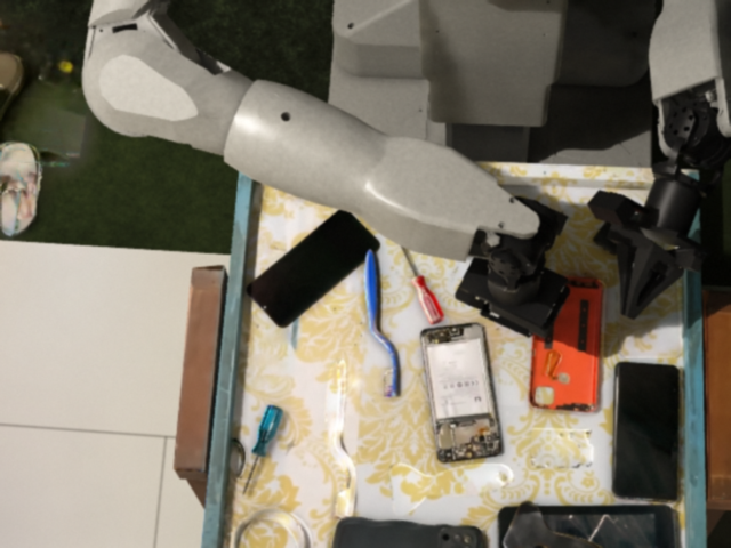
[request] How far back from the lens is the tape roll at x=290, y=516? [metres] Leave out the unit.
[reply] 1.77
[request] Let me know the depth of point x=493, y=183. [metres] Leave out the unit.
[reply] 1.59
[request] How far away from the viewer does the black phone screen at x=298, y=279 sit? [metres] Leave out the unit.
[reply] 1.89
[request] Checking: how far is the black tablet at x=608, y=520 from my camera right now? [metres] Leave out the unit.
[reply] 1.75
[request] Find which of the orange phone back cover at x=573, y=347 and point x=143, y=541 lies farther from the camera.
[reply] point x=143, y=541
